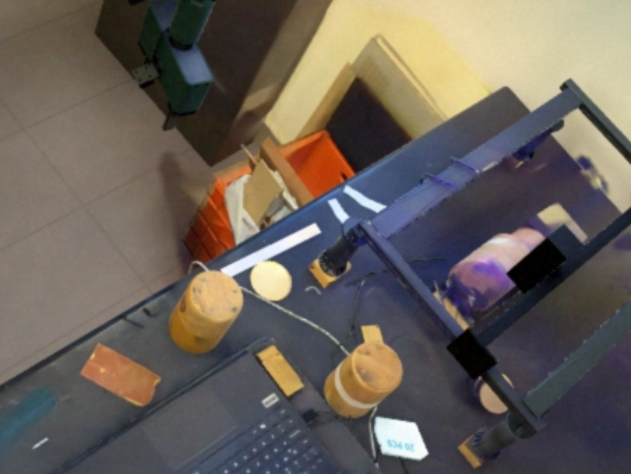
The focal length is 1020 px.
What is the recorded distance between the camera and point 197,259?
8.470ft

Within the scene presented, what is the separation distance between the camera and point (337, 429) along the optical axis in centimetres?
158.6

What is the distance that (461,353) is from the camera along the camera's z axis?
1530 millimetres

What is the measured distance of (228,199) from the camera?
7.670 ft

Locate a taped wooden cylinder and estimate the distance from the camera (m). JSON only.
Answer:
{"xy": [376, 360], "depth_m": 1.553}

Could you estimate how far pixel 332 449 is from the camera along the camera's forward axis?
5.142 feet

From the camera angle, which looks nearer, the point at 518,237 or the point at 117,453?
the point at 117,453

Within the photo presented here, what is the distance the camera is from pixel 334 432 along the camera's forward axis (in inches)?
62.30

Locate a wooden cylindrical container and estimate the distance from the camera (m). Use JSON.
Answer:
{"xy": [176, 326], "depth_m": 1.545}

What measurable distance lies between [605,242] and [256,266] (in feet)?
1.868

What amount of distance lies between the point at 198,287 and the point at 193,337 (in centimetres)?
8.9

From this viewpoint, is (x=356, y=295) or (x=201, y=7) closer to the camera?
(x=201, y=7)

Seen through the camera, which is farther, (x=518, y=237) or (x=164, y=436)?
(x=518, y=237)

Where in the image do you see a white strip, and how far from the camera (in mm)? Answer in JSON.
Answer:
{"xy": [256, 256], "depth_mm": 1708}

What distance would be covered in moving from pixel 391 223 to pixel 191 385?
0.398m

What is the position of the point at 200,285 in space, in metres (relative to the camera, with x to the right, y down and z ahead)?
(-0.170, 0.072, 1.494)

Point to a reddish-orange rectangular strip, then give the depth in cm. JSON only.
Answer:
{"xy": [120, 381], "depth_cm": 151.1}

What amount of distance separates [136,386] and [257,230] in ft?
2.804

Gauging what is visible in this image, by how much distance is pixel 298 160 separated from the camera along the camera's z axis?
2.618 metres

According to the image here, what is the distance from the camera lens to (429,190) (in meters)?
1.662

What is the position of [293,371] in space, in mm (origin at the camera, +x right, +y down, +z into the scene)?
(-34, 210, 1595)
